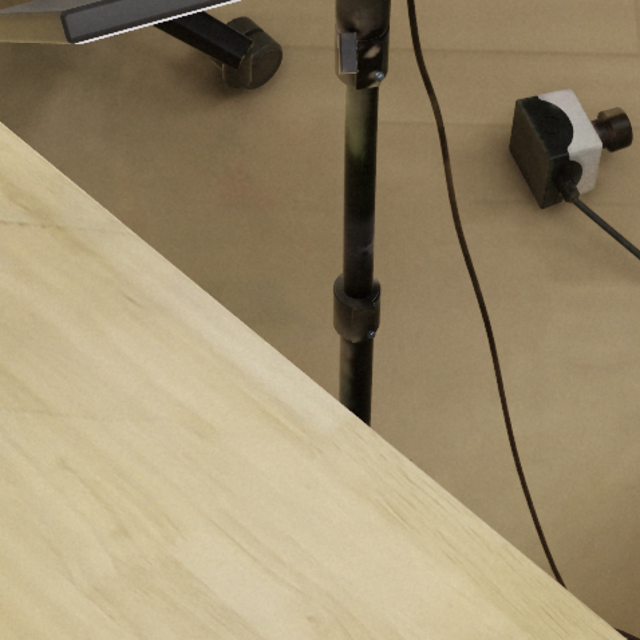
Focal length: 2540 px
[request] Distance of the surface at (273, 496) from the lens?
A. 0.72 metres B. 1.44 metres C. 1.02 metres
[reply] B
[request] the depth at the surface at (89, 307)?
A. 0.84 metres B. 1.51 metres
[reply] B
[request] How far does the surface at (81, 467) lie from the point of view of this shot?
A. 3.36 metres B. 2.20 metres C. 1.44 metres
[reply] C
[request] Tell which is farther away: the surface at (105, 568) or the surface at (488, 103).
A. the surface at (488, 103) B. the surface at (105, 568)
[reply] A
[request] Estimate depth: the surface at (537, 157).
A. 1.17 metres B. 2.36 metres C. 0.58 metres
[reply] B
